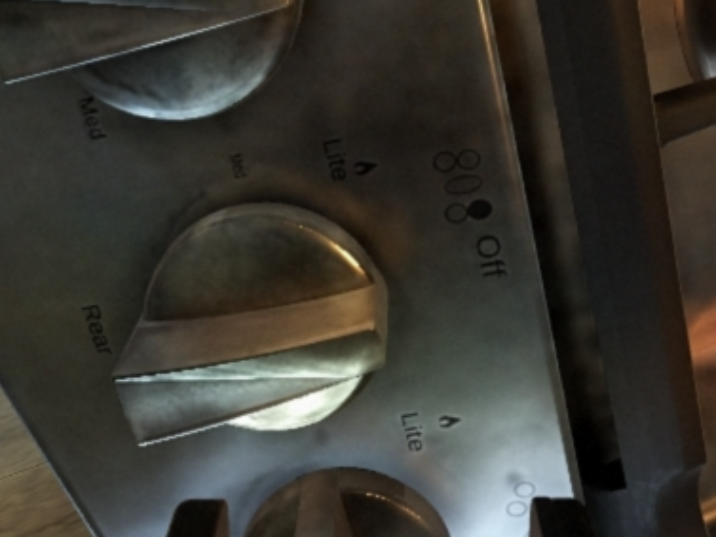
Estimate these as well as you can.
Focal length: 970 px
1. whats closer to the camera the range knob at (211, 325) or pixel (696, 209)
range knob at (211, 325)
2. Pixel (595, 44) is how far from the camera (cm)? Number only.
19.1
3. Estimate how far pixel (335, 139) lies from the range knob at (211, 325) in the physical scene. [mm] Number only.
45
